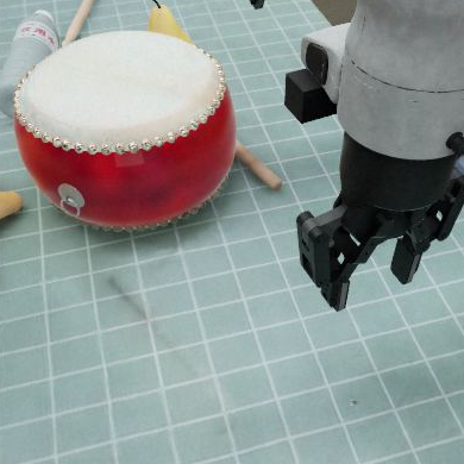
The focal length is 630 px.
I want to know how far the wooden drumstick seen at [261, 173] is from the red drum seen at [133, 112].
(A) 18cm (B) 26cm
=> A
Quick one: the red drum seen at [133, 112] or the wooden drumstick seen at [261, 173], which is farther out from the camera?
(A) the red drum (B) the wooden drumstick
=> B
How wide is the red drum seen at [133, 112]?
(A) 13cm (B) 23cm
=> B
